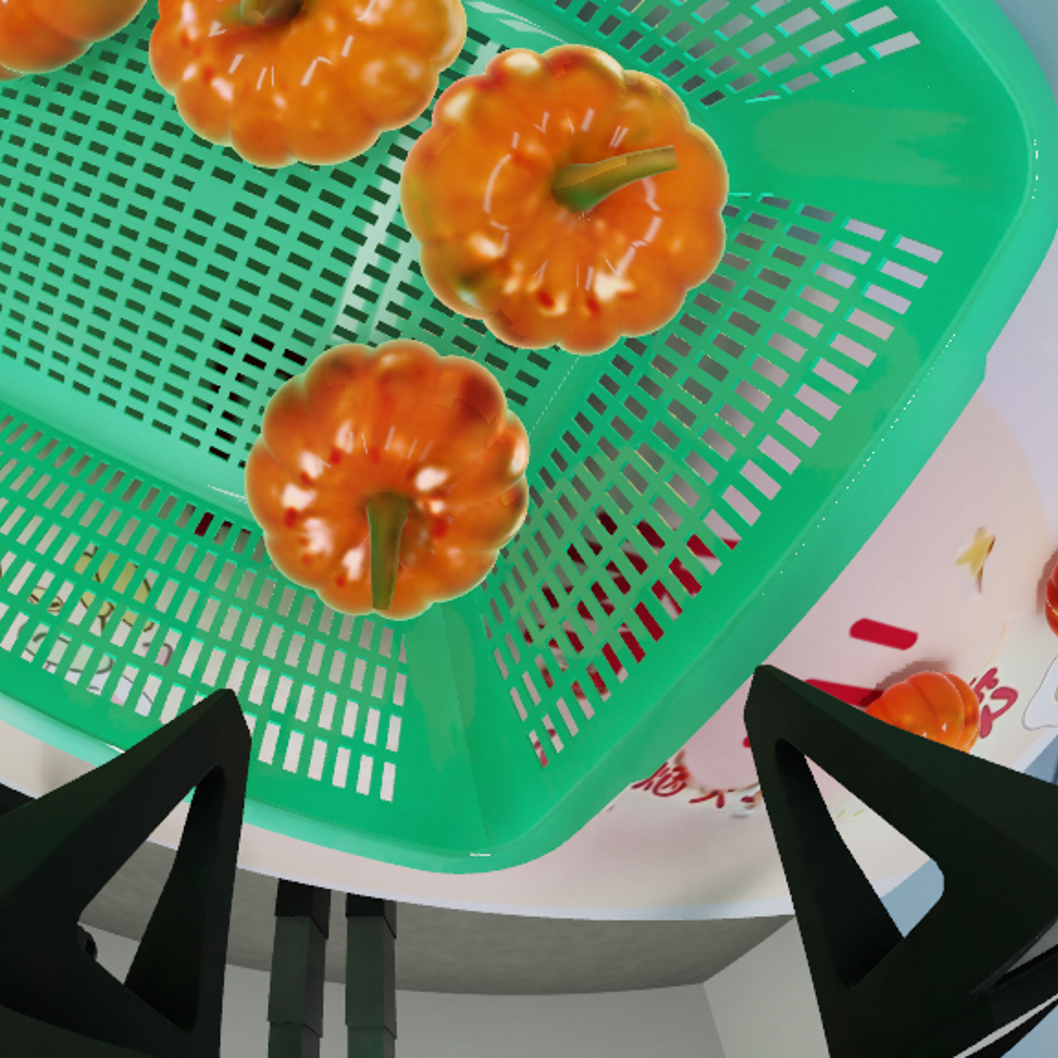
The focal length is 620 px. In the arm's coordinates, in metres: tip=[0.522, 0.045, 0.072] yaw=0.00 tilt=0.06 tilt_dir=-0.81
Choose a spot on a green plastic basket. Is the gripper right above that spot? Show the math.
Green plastic basket: pixel (899, 142)
Spot straight below the gripper: (476, 526)
Offset right in the picture ≈ 0.101 m
Offset up in the picture ≈ 0.111 m
Picture right, in the arm's axes = (cos(yaw), sin(yaw)) = (cos(0.00), sin(0.00)) = (1.000, 0.000)
Picture up, in the arm's axes = (-sin(yaw), cos(yaw)) = (0.000, 1.000)
Move = offset right × picture right + offset up × picture up = 0.101 × (1.000, 0.000) + 0.111 × (0.000, 1.000) = (0.101, 0.111) m
Target = tip + move = (0.522, 0.045) + (0.101, 0.111) = (0.623, 0.156) m
Length of the move = √(0.101² + 0.111²) = 0.150 m
Lined up (within 0.02 m)? 0.150 ≥ 0.02, so no
